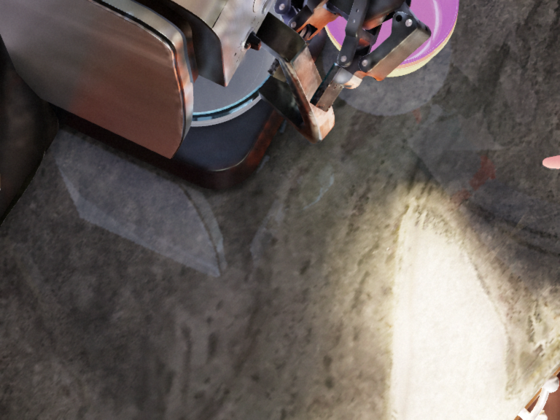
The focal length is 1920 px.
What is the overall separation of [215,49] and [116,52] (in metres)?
0.089

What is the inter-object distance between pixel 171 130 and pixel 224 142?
0.315 feet

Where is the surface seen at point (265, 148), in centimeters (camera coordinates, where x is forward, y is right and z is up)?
(169.0, -1.3, 5.4)

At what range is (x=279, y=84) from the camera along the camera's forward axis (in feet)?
5.346

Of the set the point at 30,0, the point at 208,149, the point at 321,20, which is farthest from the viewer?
the point at 208,149

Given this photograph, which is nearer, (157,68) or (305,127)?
(157,68)

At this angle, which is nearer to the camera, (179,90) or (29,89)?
(179,90)

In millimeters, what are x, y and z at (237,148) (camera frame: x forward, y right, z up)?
(1658, -37, 53)

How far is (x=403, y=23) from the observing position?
58.88 inches

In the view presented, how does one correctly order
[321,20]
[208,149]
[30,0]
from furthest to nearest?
[208,149], [321,20], [30,0]

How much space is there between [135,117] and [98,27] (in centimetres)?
18.0

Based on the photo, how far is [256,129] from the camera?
1.662m

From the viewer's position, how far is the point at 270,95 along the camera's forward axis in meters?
1.627

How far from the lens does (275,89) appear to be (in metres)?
1.628

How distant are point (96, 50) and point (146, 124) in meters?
0.134

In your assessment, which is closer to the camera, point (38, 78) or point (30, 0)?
point (30, 0)

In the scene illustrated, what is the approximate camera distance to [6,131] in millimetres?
1640

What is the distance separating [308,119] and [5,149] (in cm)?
26.6

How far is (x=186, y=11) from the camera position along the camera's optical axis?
1.366 meters

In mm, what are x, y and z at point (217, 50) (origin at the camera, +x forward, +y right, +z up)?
(1409, -46, 117)

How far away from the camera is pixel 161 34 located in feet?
4.520

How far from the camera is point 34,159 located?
1.694m

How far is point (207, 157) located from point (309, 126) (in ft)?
0.335
